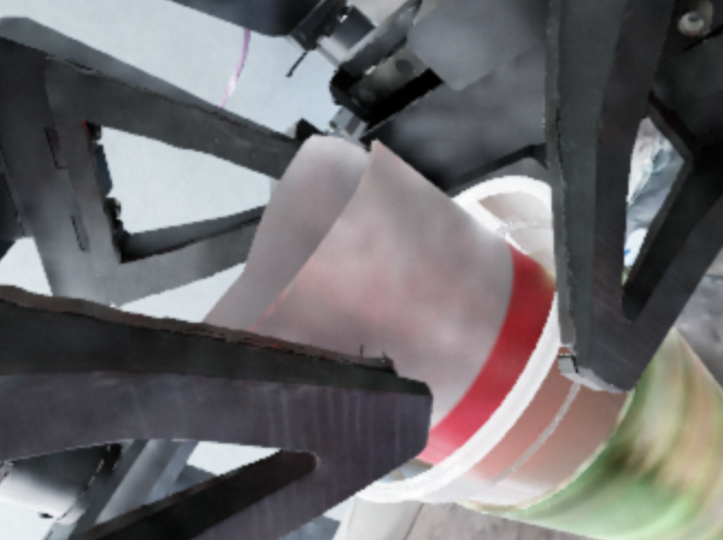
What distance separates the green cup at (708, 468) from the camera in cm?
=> 12 cm
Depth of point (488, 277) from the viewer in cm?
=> 10 cm
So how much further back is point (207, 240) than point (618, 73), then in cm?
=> 7 cm
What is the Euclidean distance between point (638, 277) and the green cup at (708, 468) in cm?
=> 6 cm
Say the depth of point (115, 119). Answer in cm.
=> 13 cm
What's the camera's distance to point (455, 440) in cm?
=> 10 cm
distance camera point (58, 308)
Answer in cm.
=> 7 cm
